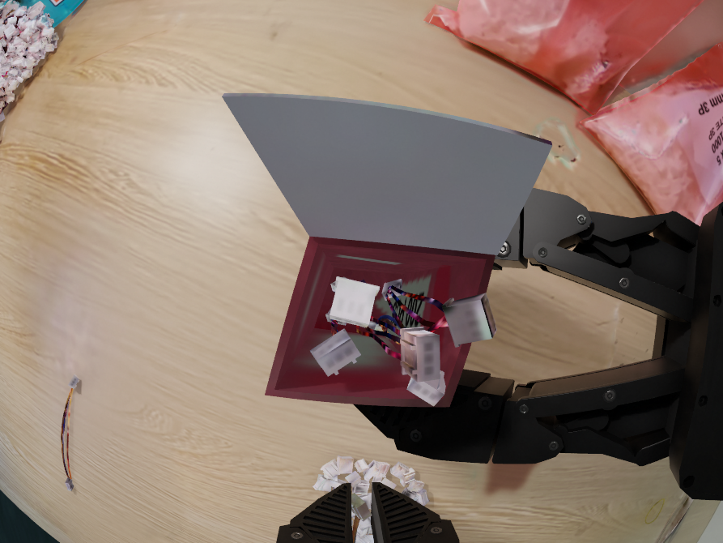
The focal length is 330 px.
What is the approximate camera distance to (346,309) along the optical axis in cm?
6.7

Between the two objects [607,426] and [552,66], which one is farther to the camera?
[552,66]

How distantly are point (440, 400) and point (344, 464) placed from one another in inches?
5.12

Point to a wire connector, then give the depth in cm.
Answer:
[418, 340], 6.3 cm

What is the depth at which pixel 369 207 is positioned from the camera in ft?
0.20

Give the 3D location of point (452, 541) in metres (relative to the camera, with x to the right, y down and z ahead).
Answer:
(0.036, 0.101, 0.094)

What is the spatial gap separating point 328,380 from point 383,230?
0.04 metres

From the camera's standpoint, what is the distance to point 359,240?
7.4 cm

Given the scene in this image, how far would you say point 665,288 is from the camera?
2.62 inches

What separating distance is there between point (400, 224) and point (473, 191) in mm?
18

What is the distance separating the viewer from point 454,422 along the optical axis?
0.326 ft

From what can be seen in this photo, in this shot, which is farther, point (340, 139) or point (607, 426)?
point (607, 426)

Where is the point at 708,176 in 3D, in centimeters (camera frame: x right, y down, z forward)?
(25.4, -6.8, 14.3)

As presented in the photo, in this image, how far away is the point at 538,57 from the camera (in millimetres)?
171

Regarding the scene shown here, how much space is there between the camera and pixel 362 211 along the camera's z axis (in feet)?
0.20

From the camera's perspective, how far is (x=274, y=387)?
0.07 m

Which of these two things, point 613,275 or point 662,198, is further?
point 662,198

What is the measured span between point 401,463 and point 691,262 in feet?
0.59
